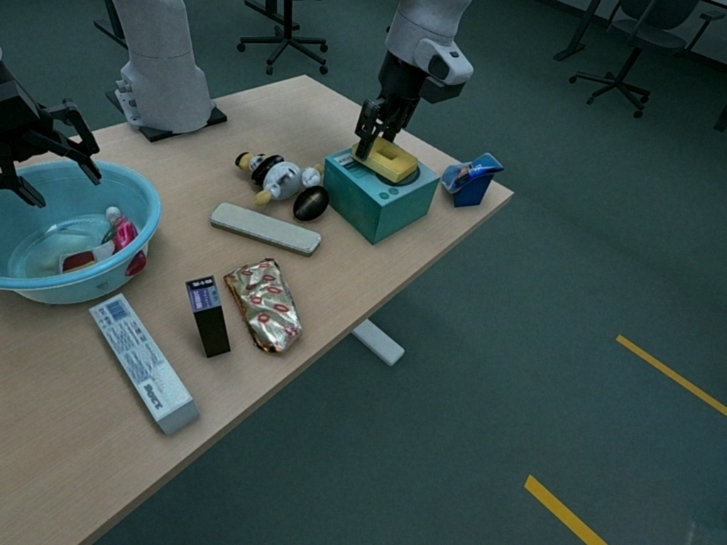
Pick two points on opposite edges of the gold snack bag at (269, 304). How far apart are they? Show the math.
Physical size ≈ 7.5 cm
Edge pixels: (242, 318), (291, 294)
Size in the image = √((291 - 242)² + (318 - 294)²) = 55 px
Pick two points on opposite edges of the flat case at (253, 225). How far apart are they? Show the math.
Physical size ≈ 18.8 cm
Edge pixels: (212, 212), (317, 247)
Size in the image = √((317 - 212)² + (247 - 212)²) = 111 px
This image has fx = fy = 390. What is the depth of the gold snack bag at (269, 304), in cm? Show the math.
Depth = focal length × physical size / size in the image = 390 × 7.5 / 55 = 53.2 cm
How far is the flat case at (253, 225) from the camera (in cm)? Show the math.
Depth = focal length × physical size / size in the image = 390 × 18.8 / 111 = 66.1 cm
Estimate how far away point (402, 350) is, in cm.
134.1
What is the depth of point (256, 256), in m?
0.638
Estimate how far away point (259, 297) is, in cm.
55.6
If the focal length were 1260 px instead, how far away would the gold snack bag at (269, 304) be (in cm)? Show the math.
Depth = focal length × physical size / size in the image = 1260 × 7.5 / 55 = 171.8 cm
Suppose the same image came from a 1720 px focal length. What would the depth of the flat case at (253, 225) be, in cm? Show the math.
Depth = focal length × physical size / size in the image = 1720 × 18.8 / 111 = 291.3 cm
